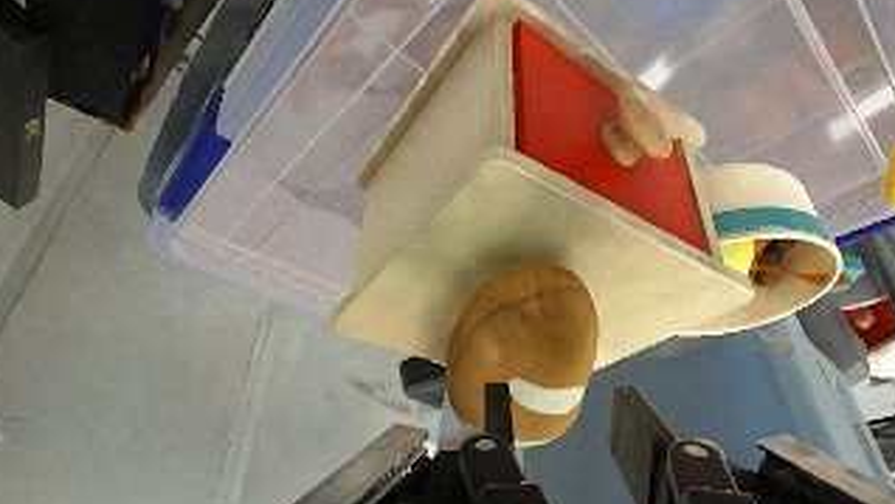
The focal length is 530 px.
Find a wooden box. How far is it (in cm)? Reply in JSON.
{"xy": [462, 161], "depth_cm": 20.6}
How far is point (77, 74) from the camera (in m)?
0.377
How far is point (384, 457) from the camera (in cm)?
10.6
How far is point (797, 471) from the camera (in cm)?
11.3
